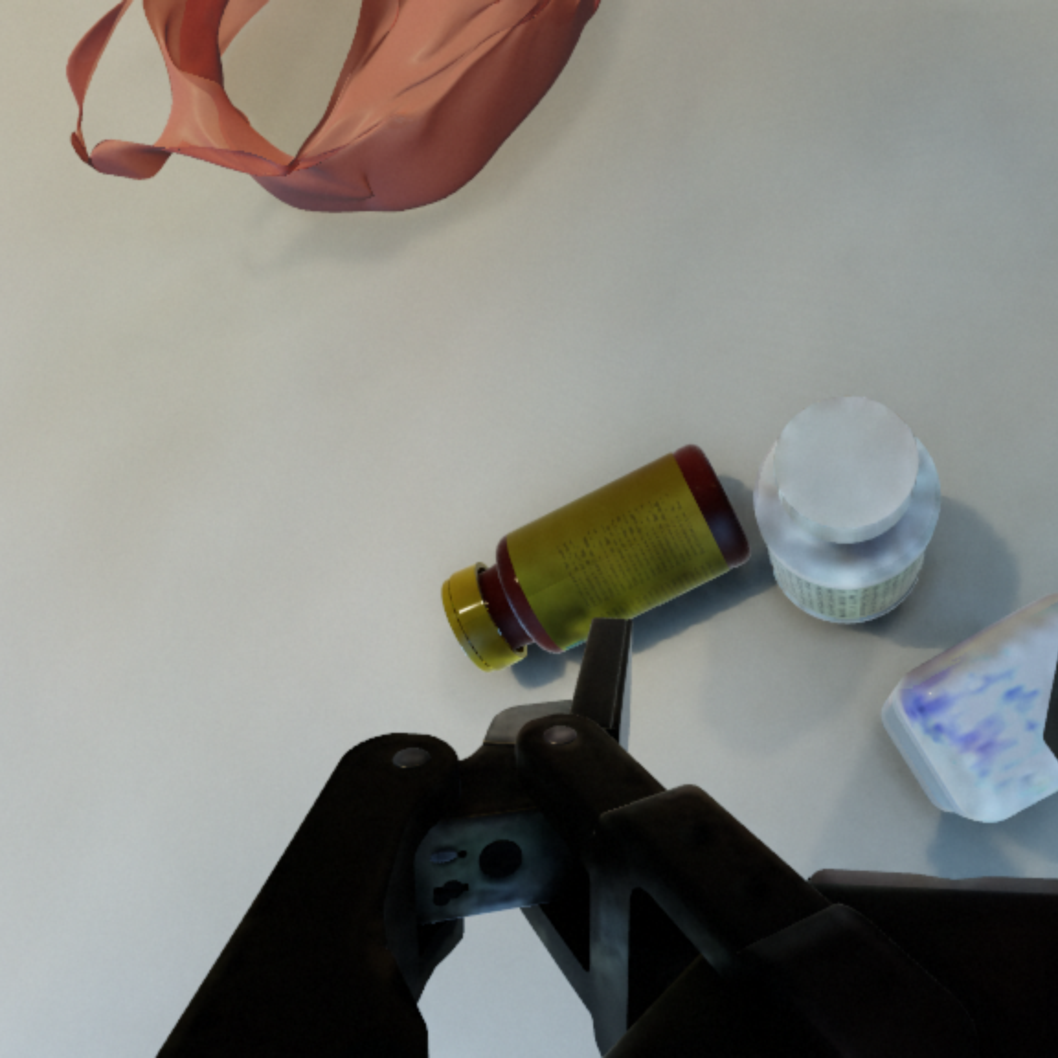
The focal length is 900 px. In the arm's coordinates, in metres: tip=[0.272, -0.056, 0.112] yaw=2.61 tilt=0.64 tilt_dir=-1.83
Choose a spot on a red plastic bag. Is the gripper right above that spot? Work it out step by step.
Red plastic bag: pixel (432, 125)
Going straight down, the gripper lands at: (838, 723)
Error right in the image ~ -0.162 m
Error up in the image ~ 0.239 m
Image right, in the arm's axes = (cos(yaw), sin(yaw)) = (cos(2.61), sin(2.61)) = (-0.862, 0.507)
Image up, in the arm's axes = (-sin(yaw), cos(yaw)) = (-0.507, -0.862)
Move = error right * image right + error up * image up = -0.162 * (-0.862, 0.507) + 0.239 * (-0.507, -0.862) = (0.018, -0.288) m
Goal = tip + move = (0.272, -0.056) + (0.018, -0.288) = (0.290, -0.344) m
Distance to move = sqrt(0.018**2 + (-0.288)**2) = 0.289 m
Lined up (within 0.02 m)? 0.289 >= 0.02, so no
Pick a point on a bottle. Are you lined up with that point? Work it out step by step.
Bottle: pixel (568, 561)
Going straight down, the gripper lands at: (838, 723)
Error right in the image ~ -0.089 m
Error up in the image ~ 0.049 m
Image right, in the arm's axes = (cos(yaw), sin(yaw)) = (cos(2.61), sin(2.61)) = (-0.862, 0.507)
Image up, in the arm's axes = (-sin(yaw), cos(yaw)) = (-0.507, -0.862)
Move = error right * image right + error up * image up = -0.089 * (-0.862, 0.507) + 0.049 * (-0.507, -0.862) = (0.052, -0.087) m
Goal = tip + move = (0.272, -0.056) + (0.052, -0.087) = (0.324, -0.143) m
Distance to move = sqrt(0.052**2 + (-0.087)**2) = 0.101 m
Lined up (within 0.02 m)? 0.101 >= 0.02, so no
